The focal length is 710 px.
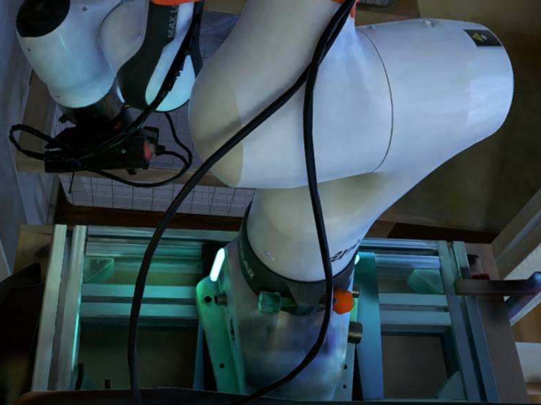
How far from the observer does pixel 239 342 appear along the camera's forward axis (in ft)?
2.340

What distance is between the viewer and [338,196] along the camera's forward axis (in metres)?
0.598

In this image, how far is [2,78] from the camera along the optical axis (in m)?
1.178

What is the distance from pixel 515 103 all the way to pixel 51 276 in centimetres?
116.0

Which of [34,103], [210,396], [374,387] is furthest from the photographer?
[34,103]

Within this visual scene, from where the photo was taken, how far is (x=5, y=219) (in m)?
1.073

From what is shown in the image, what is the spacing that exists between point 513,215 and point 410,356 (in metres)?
0.663

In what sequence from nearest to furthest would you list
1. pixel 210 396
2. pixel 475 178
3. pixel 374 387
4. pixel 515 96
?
pixel 210 396 → pixel 374 387 → pixel 475 178 → pixel 515 96

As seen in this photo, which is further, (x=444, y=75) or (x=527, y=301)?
(x=527, y=301)

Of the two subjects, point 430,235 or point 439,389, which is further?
point 430,235

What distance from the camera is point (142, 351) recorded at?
79.8 centimetres

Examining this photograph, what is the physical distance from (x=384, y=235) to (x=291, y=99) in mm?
1062

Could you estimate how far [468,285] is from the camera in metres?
0.856

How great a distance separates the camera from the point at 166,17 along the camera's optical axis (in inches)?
29.07

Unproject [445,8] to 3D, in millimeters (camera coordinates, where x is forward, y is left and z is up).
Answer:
(1694, -414, 459)

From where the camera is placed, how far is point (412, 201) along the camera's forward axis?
1390mm

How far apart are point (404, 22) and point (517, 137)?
3.557 feet

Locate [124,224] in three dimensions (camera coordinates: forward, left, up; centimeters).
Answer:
(183.5, 37.9, -5.8)

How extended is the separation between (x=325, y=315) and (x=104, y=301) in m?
0.391

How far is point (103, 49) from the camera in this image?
83.7 cm

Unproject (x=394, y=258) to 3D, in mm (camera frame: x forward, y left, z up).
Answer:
(875, -151, -69)

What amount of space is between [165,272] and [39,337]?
0.562 feet

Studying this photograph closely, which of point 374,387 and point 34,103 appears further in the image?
point 34,103
